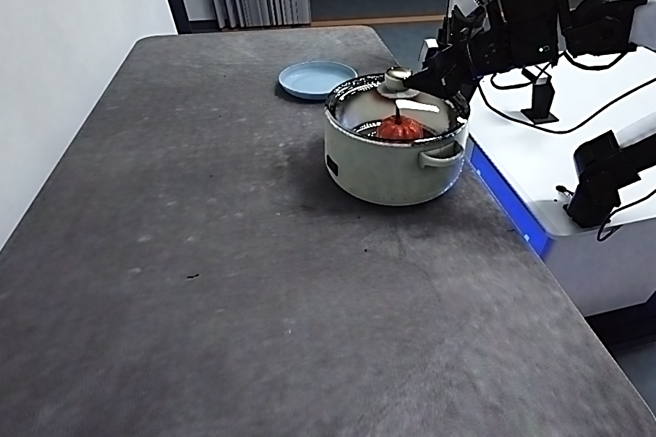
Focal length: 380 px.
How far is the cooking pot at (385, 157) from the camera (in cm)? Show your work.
True size: about 23.0 cm
Edge pixels: (324, 153), (462, 164)
Size in pixels = sqrt((462 - 324)^2 + (164 - 153)^2) = 138 px
Depth = focal length * true size / size in pixels = 380 * 23.0 / 138 = 63.3 cm
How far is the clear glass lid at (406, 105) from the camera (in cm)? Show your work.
True size: about 23.4 cm
Edge pixels: (325, 105), (469, 105)
Size in pixels = 469 - 325 = 144 px
Depth = focal length * true size / size in pixels = 380 * 23.4 / 144 = 61.8 cm
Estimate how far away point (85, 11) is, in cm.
92.4
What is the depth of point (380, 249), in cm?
57.6
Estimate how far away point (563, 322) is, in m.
0.490
